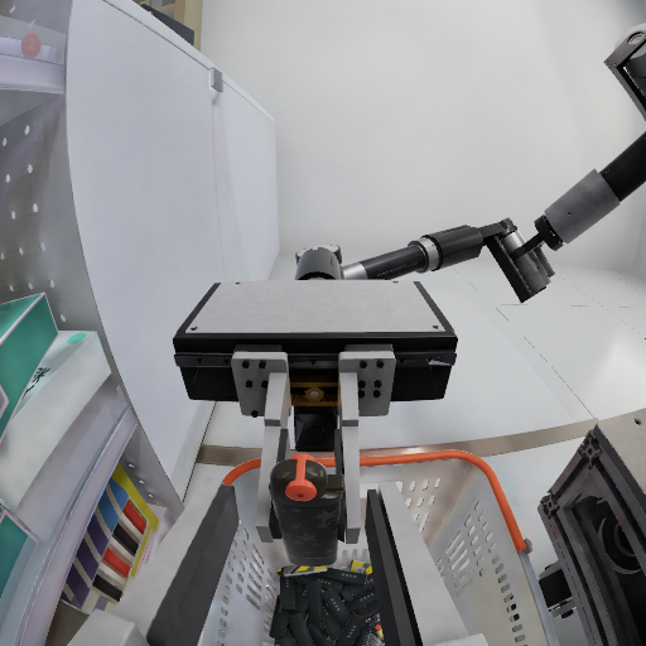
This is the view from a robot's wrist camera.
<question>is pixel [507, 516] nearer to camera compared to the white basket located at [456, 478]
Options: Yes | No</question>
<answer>Yes</answer>
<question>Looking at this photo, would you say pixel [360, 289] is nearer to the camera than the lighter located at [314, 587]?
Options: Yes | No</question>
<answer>Yes</answer>
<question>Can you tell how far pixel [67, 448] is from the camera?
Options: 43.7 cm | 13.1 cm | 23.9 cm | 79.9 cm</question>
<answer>13.1 cm</answer>
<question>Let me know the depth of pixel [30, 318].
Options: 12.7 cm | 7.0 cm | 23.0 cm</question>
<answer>12.7 cm</answer>
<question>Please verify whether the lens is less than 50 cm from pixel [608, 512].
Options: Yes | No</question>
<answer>Yes</answer>
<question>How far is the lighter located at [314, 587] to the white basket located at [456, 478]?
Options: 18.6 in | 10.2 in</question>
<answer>10.2 in</answer>
